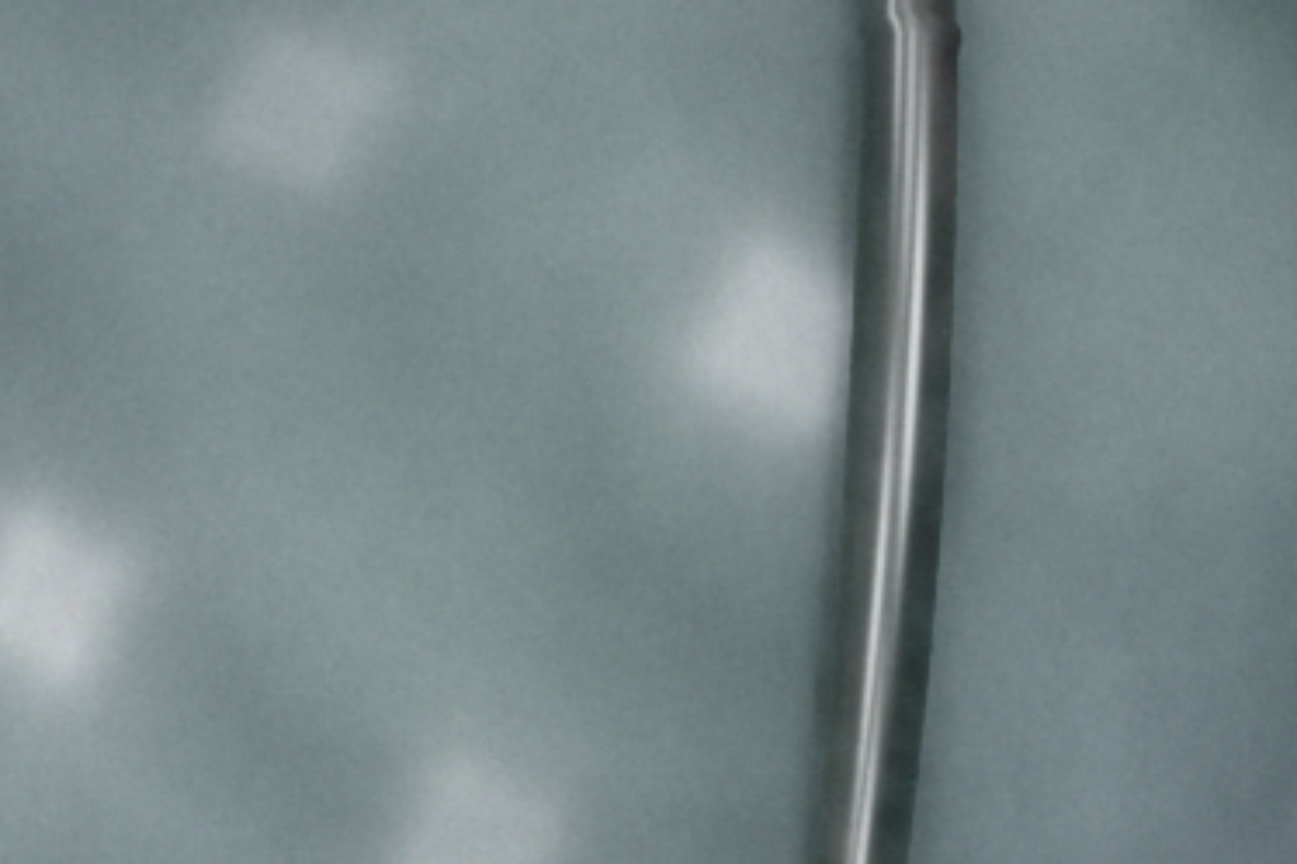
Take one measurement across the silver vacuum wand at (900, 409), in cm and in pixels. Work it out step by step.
True size ≈ 3.1 cm
Edge pixels: (846, 406), (949, 412)
Size in pixels = √((949 − 846)² + (412 − 406)²) = 103 px
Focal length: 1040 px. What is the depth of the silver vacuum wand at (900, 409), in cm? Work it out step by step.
Depth = focal length × true size ÷ size in pixels = 1040 × 3.1 ÷ 103 = 31.3 cm
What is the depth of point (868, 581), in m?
0.30
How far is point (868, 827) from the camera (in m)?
0.30
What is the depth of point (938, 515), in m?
0.30
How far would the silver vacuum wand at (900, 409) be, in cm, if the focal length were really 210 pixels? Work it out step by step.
Depth = focal length × true size ÷ size in pixels = 210 × 3.1 ÷ 103 = 6.3 cm
